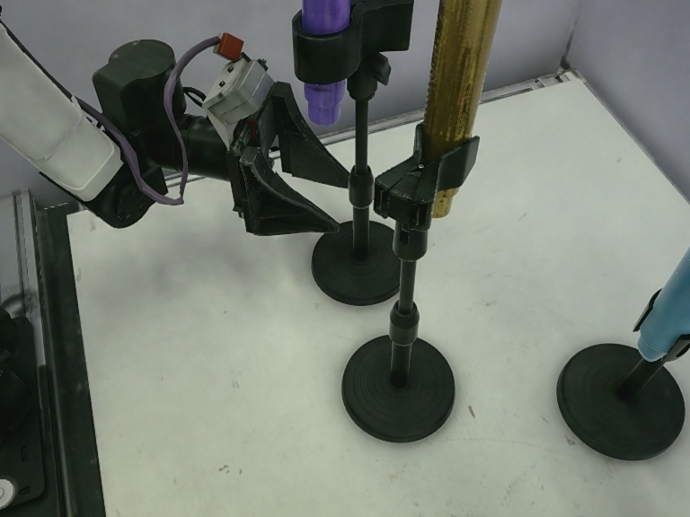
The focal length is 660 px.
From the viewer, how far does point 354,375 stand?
2.100 feet

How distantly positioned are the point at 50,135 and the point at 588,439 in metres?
0.526

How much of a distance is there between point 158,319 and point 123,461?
154 mm

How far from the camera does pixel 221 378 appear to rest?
66.0 centimetres

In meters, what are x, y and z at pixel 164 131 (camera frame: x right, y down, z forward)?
(-0.167, -0.118, 0.611)

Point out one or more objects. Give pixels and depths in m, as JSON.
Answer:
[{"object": "black microphone stand", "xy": [604, 396], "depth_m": 0.617}]

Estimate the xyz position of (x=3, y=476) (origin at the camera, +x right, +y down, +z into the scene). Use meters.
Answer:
(-0.309, 0.197, 0.596)

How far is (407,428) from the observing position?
1.995 feet

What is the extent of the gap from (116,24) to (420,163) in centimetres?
44.6

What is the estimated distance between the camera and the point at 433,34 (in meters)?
0.849

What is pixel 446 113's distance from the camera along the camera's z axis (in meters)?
0.402

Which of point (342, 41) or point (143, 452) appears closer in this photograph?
point (342, 41)

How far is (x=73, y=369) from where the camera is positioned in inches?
26.84

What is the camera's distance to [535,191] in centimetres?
79.8

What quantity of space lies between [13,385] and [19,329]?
0.096 m

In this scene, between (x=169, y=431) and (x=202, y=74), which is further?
(x=202, y=74)

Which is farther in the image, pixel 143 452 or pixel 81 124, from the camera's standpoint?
pixel 143 452

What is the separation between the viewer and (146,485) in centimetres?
59.9
